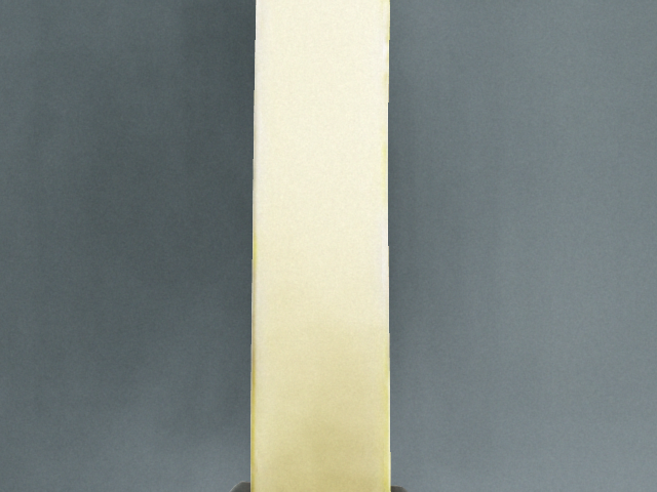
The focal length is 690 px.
Query: The spot at pixel (x=574, y=317) closer than 200 mm to the lens?
[a] Yes
[b] No
Result: a
Query: Check: the spot at pixel (x=218, y=3) nearer than 100 mm to camera?
[a] Yes
[b] No
Result: b
Query: What's the depth to the spot at pixel (x=631, y=269)?
[a] 83 mm
[b] 163 mm
Result: b
